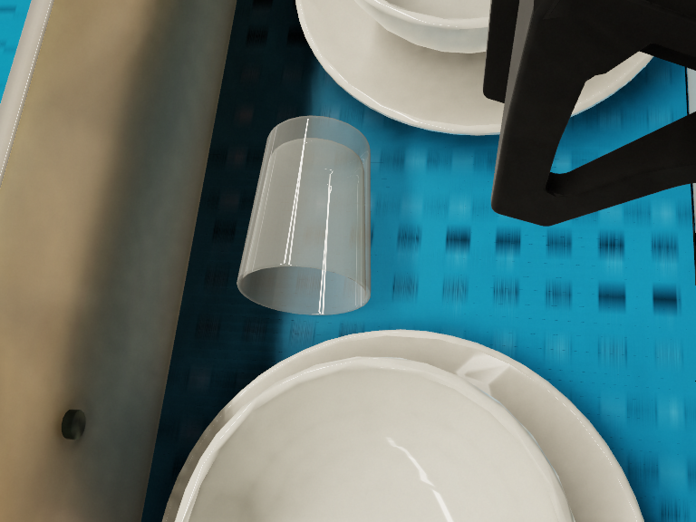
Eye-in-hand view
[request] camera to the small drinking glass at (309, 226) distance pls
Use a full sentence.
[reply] From where the picture was taken, the small drinking glass at (309, 226) is about 26.9 centimetres away.
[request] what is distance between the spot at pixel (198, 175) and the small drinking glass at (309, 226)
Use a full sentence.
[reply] The spot at pixel (198, 175) and the small drinking glass at (309, 226) are 8.0 centimetres apart.
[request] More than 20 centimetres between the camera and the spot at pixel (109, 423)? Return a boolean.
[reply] True
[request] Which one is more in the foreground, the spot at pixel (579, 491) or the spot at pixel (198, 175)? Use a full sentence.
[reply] In the comparison between the spot at pixel (579, 491) and the spot at pixel (198, 175), the closer to the camera is the spot at pixel (579, 491).
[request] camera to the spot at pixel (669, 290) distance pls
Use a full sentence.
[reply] Along the camera's viewing axis, the spot at pixel (669, 290) is 28.8 centimetres out.
